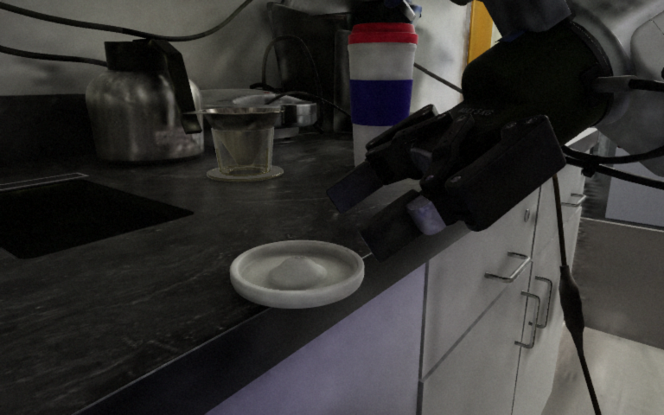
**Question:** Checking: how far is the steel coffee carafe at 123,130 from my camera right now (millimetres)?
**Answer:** About 614 millimetres.

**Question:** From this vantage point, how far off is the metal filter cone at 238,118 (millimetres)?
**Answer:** About 518 millimetres.

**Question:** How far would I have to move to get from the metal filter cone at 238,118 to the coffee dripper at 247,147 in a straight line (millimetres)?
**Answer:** About 38 millimetres.

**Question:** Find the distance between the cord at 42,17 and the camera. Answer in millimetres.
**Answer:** About 559 millimetres.

